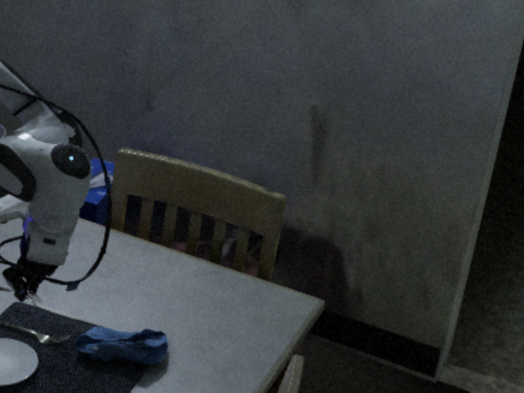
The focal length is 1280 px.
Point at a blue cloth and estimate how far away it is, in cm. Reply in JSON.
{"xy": [96, 344], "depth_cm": 247.5}
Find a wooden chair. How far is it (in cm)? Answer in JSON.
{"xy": [242, 194], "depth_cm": 288.9}
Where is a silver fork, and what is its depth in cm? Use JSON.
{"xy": [54, 339], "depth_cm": 251.3}
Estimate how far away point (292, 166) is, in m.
3.662
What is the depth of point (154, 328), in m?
2.609
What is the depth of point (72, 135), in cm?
222.7
